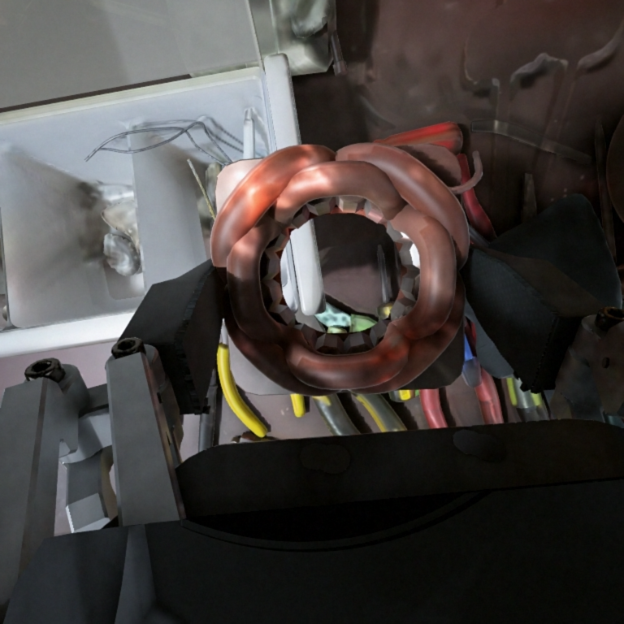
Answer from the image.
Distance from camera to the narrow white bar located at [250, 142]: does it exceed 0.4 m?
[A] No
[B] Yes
A
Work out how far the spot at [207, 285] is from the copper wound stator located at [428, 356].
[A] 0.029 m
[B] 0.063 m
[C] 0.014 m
B
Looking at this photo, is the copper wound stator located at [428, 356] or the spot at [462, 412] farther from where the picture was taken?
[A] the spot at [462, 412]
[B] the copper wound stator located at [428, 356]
A
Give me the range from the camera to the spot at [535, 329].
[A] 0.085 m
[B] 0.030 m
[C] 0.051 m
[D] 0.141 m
A
